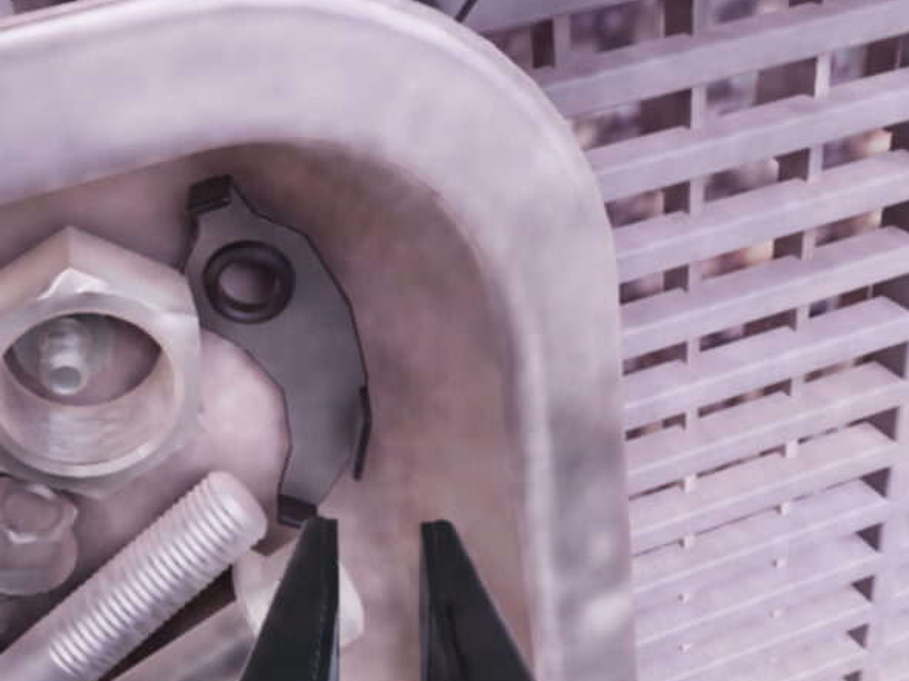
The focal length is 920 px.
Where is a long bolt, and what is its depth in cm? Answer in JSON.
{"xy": [182, 540], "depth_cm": 11.4}
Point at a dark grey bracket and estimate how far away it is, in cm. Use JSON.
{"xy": [293, 338], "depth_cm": 11.1}
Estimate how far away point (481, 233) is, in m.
0.081
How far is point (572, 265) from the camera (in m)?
0.085
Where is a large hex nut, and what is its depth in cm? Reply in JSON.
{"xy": [168, 421], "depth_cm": 10.1}
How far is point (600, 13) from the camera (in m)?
0.131
